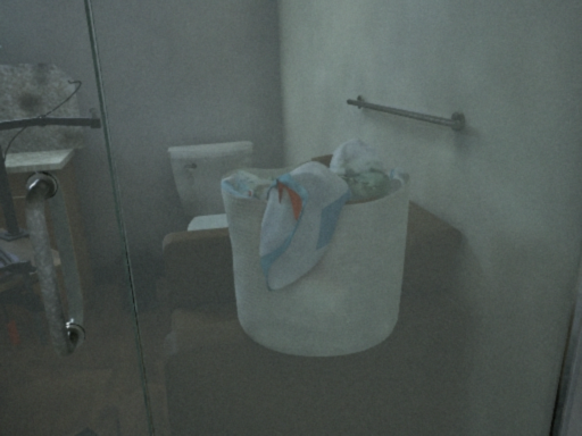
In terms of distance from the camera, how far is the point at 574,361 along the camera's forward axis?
876mm

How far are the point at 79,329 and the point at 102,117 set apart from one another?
277mm

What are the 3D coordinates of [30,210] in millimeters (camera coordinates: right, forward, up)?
(-280, 519, 8)

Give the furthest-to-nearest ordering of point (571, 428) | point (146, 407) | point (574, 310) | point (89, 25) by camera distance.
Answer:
point (571, 428) → point (574, 310) → point (146, 407) → point (89, 25)

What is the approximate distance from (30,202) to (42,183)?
0.04 metres

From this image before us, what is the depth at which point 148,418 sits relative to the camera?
700 mm

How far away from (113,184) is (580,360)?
851 millimetres

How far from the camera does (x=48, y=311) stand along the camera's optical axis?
0.56 m

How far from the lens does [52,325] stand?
56.0 centimetres

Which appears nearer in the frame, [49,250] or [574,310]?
[49,250]

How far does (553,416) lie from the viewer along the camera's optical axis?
0.92 metres

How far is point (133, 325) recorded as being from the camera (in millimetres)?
650

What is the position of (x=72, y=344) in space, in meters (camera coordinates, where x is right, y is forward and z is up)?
(-0.270, 0.595, -0.156)

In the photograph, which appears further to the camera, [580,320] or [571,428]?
[571,428]

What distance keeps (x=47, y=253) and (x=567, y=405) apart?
0.93 meters

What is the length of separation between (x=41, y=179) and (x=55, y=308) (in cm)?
14.9

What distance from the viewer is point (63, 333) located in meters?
0.57

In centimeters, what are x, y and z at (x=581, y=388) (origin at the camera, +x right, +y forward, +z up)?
(53.2, 88.4, -31.3)

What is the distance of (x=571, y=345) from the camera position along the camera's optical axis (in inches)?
34.19

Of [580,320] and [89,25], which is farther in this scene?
[580,320]

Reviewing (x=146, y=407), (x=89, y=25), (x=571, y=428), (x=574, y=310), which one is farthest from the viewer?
(x=571, y=428)

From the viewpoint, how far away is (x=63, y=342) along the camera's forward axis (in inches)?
22.44

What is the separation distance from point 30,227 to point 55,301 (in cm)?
9.2
